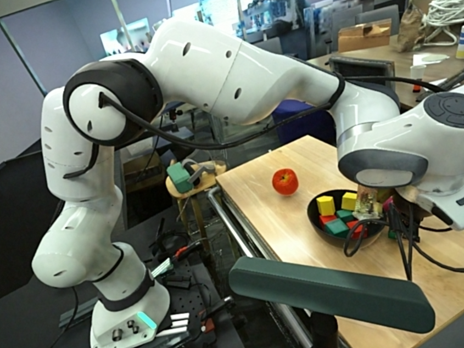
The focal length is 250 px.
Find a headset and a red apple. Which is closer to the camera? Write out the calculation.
Headset: pixel (185, 179), depth ≈ 105.7 cm
Red apple: pixel (281, 178), depth ≈ 75.2 cm
Comparison: 75.2 < 105.7
Closer to the camera: red apple
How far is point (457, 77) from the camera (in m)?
1.472
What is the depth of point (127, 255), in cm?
56.8
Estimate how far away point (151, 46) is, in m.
0.319
